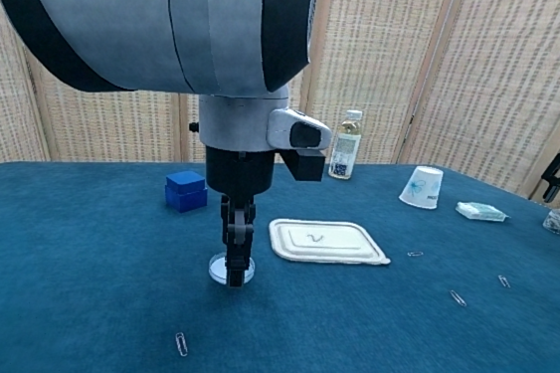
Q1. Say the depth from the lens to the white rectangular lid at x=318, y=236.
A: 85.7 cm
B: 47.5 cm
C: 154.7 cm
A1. B: 47.5 cm

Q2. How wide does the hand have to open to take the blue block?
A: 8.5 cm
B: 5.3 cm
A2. A: 8.5 cm

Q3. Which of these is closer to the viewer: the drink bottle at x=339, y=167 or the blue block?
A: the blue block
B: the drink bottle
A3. A: the blue block

